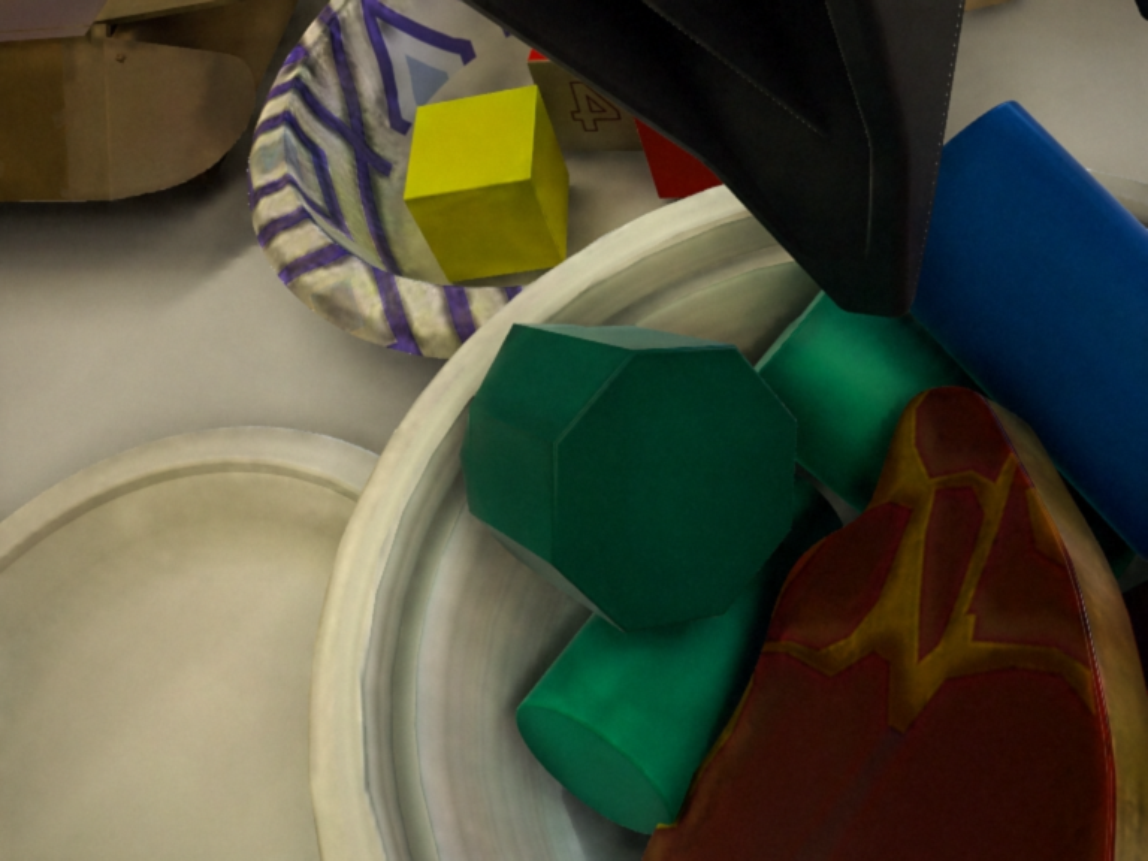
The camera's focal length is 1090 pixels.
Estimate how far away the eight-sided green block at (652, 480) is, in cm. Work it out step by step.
True span ~ 4.9 cm
Edges: (462, 470), (793, 489)
Apparent span = sqrt((793 - 462)**2 + (489 - 470)**2) = 332 px
Depth = focal length * true span / apparent span = 1090 * 4.9 / 332 = 16.1 cm
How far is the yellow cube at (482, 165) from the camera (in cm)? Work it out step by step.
True span ~ 4.0 cm
Edges: (470, 97), (502, 274)
Apparent span = sqrt((502 - 470)**2 + (274 - 97)**2) = 180 px
Depth = focal length * true span / apparent span = 1090 * 4.0 / 180 = 24.2 cm
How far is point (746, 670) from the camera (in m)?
0.168
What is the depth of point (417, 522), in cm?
16.6
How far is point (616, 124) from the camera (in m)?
0.261
